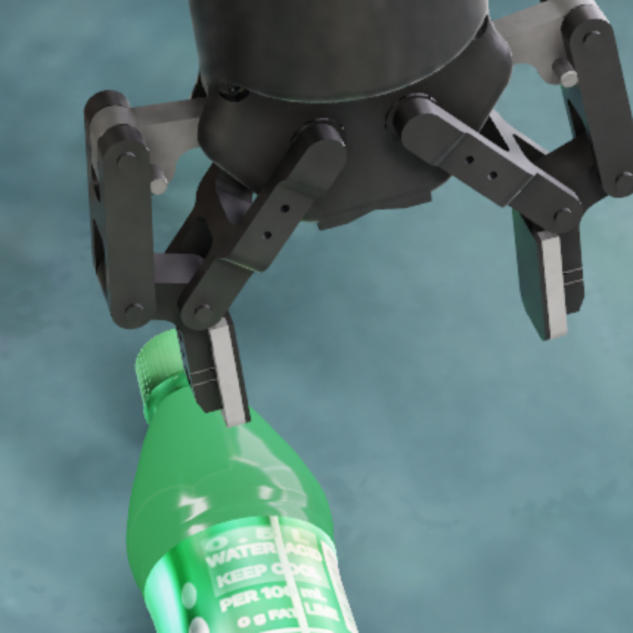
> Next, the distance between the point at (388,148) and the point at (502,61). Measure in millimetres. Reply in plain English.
Straight-line distance, the point at (388,148) to the point at (502,61): 37 millimeters.
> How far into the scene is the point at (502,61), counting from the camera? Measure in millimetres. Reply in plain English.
The camera depth at the point at (502,61) is 731 millimeters.
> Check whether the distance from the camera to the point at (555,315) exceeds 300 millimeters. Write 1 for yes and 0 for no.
1
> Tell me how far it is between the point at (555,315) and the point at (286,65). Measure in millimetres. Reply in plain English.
The real-world distance between the point at (555,315) and the point at (286,65) is approximately 136 millimeters.
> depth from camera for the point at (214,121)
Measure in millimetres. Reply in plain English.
Judging by eye, the point at (214,121) is 720 millimeters from the camera.
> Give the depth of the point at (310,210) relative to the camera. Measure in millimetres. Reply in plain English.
From the lens, the point at (310,210) is about 742 millimeters away.
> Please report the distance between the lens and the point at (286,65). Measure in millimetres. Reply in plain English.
The distance between the lens and the point at (286,65) is 690 millimeters.
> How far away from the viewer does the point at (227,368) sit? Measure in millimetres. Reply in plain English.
The point at (227,368) appears at a camera distance of 766 millimeters.
